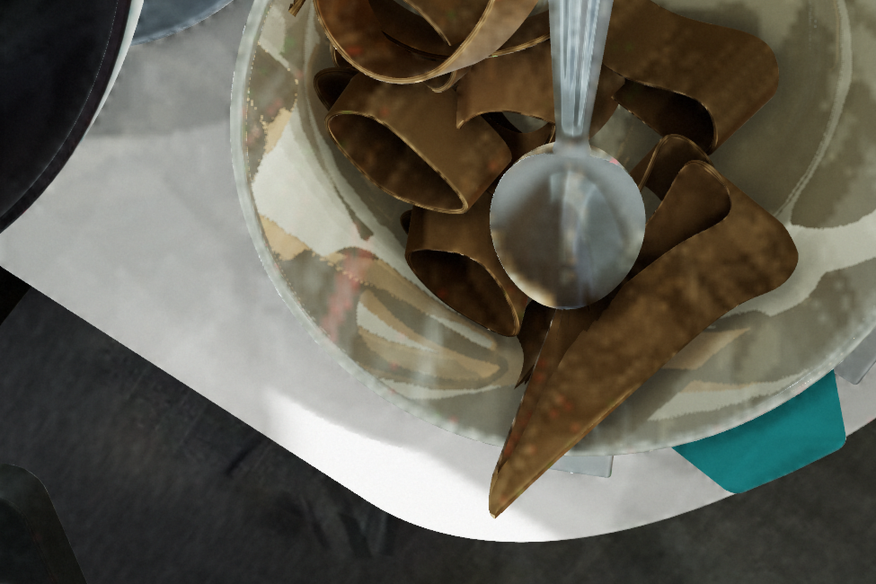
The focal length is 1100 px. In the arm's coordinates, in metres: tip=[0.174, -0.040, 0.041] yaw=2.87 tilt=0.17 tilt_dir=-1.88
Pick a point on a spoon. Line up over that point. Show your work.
Spoon: at (579, 217)
Going straight down, the gripper lands at: (444, 75)
Gap right in the image ≈ 0.028 m
Gap up in the image ≈ -0.025 m
Image right, in the arm's axes = (cos(yaw), sin(yaw)) = (cos(2.87), sin(2.87)) = (-0.963, 0.268)
Image up, in the arm's axes = (-sin(yaw), cos(yaw)) = (-0.268, -0.963)
Move = gap right × image right + gap up × image up = 0.028 × (-0.963, 0.268) + (-0.025) × (-0.268, -0.963) = (-0.020, 0.032) m
Goal = tip + move = (0.174, -0.040) + (-0.020, 0.032) = (0.154, -0.008) m
Distance to move = √((-0.020)² + 0.032²) = 0.038 m
Lined up already (within 0.02 m)? 0.038 ≥ 0.02, so no
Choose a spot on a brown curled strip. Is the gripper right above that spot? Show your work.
Brown curled strip: at (726, 268)
Going straight down, the gripper lands at: (444, 75)
Gap right in the image ≈ 0.058 m
Gap up in the image ≈ -0.036 m
Image right, in the arm's axes = (cos(yaw), sin(yaw)) = (cos(2.87), sin(2.87)) = (-0.963, 0.268)
Image up, in the arm's axes = (-sin(yaw), cos(yaw)) = (-0.268, -0.963)
Move = gap right × image right + gap up × image up = 0.058 × (-0.963, 0.268) + (-0.036) × (-0.268, -0.963) = (-0.046, 0.050) m
Goal = tip + move = (0.174, -0.040) + (-0.046, 0.050) = (0.128, 0.010) m
Distance to move = √((-0.046)² + 0.050²) = 0.068 m
Lined up (within 0.02 m)? 0.068 ≥ 0.02, so no
